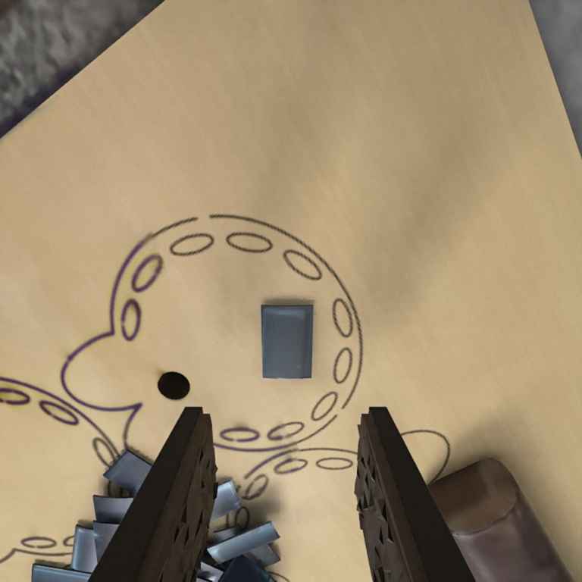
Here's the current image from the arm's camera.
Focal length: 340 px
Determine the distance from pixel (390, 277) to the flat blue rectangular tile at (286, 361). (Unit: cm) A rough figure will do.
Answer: 4 cm
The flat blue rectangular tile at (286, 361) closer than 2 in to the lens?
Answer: No
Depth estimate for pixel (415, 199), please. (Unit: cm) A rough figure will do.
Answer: 9 cm
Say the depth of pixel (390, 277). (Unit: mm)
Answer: 101 mm
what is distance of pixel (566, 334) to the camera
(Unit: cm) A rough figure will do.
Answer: 11 cm
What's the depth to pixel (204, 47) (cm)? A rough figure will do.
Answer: 8 cm
